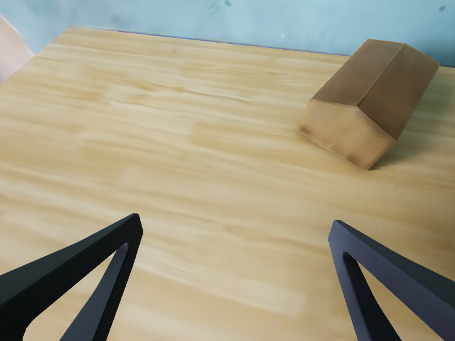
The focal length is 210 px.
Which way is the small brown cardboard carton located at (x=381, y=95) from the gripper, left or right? right
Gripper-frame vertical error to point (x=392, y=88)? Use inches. 1.9 inches up
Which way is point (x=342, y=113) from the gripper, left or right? right
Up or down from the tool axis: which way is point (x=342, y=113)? up
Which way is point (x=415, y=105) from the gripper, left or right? right
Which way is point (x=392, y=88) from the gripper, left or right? right
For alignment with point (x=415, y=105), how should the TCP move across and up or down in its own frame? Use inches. 6.8 inches right, 1.3 inches up
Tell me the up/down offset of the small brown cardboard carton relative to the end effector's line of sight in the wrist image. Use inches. 1.7 inches up
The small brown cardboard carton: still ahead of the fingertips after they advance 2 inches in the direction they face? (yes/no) yes
